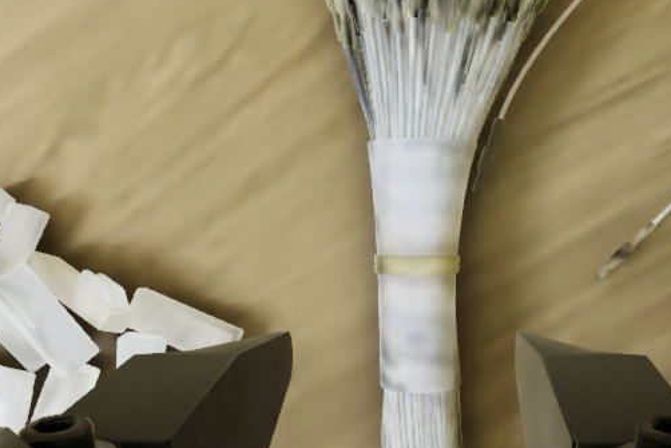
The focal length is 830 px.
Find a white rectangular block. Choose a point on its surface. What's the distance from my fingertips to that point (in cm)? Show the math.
Where the fingertips would meet: pixel (402, 342), depth ≈ 13.1 cm
White rectangular block: pixel (30, 292), depth ≈ 18.0 cm
Ahead = object depth − fingertip depth = 18.0 − 13.1 = 4.9 cm
Right of the fingertips ≈ -8.3 cm
Down from the fingertips ≈ -0.7 cm
Total distance = √(ahead² + right² + down²) = √(4.9² + (-8.3)² + (-0.7)²) = 9.7 cm
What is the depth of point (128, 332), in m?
0.191
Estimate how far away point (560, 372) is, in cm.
9.0
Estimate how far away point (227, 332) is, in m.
0.192
